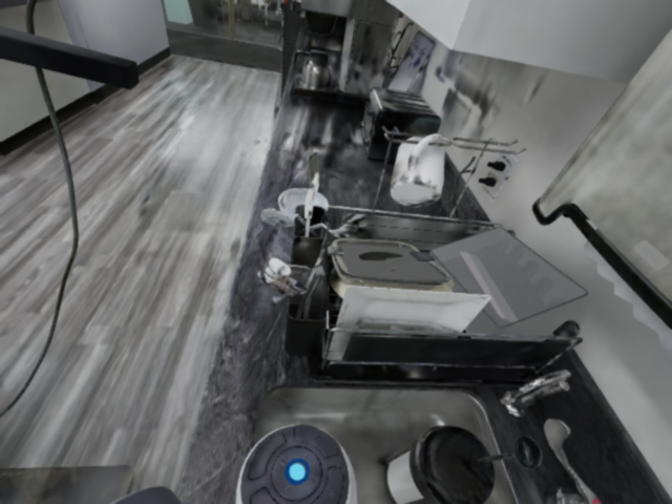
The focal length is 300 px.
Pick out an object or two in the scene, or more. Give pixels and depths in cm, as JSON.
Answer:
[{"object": "black dish rack", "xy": [425, 352], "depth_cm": 44.9}]

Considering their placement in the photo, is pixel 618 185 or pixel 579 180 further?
pixel 579 180

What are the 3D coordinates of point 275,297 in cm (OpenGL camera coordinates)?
(-12.5, -9.5, -61.1)

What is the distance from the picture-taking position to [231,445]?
42.2cm

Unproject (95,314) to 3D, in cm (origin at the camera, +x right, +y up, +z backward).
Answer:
(-116.3, -30.1, -142.4)

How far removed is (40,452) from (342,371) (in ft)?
4.209

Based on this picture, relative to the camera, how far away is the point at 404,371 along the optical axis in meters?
0.530

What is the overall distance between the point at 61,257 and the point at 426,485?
81.00 inches

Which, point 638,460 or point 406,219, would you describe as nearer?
point 638,460

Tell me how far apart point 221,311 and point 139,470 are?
688mm

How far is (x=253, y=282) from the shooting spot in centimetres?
62.9

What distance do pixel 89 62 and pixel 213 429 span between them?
1.493 ft

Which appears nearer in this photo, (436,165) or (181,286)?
(436,165)

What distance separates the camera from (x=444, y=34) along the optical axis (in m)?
0.369

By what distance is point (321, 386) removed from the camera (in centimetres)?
50.6

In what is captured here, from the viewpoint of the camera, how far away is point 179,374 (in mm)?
1295

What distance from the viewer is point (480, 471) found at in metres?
0.381

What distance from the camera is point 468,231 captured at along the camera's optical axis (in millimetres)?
651
